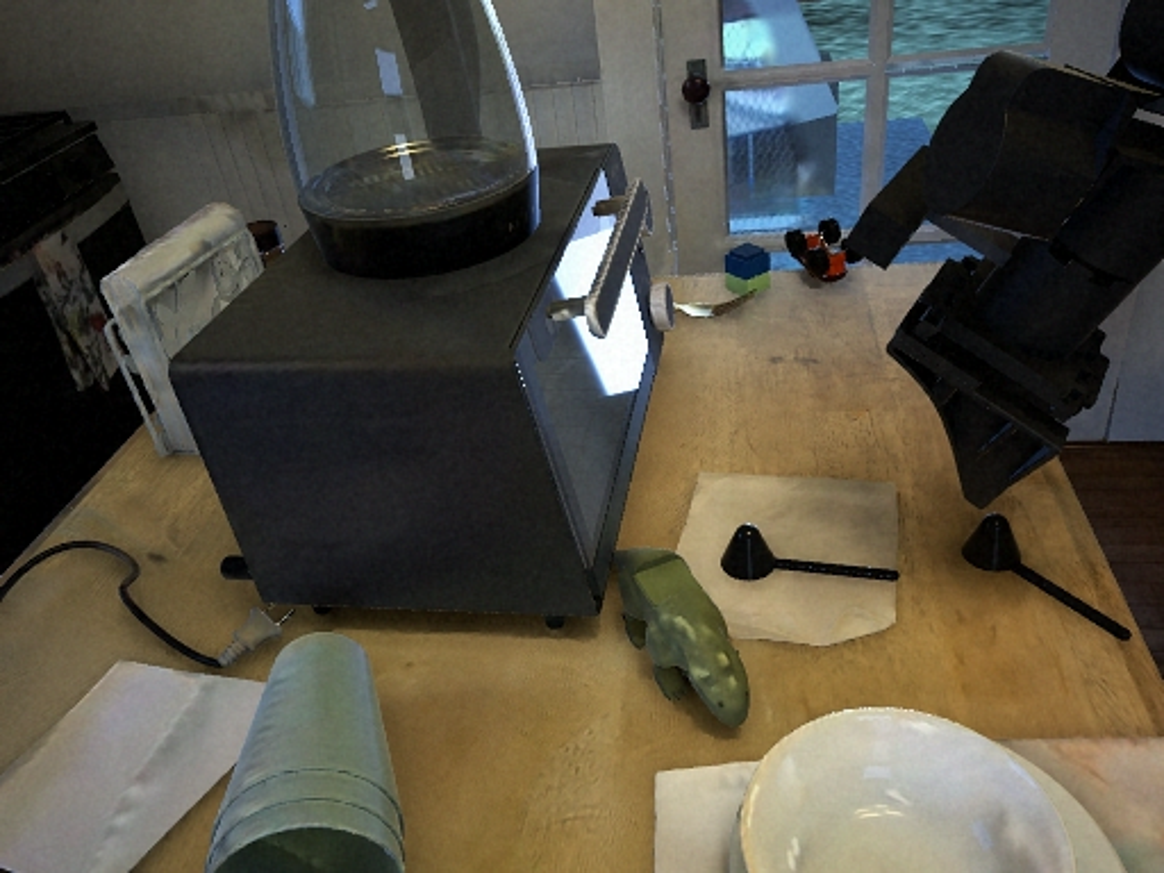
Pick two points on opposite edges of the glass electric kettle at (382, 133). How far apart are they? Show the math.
Actual size ≈ 14.6 cm
Opposite edges: (284, 147), (527, 113)
Size in the image = √((527 − 284)² + (147 − 113)²) = 245 px
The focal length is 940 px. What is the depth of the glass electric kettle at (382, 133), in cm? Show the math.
Depth = focal length × actual size ÷ size in the image = 940 × 14.6 ÷ 245 = 56.0 cm
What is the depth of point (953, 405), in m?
0.514
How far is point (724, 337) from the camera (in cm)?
89.8
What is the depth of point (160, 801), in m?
0.526
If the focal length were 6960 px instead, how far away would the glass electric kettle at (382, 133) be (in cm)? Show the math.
Depth = focal length × actual size ÷ size in the image = 6960 × 14.6 ÷ 245 = 414.8 cm
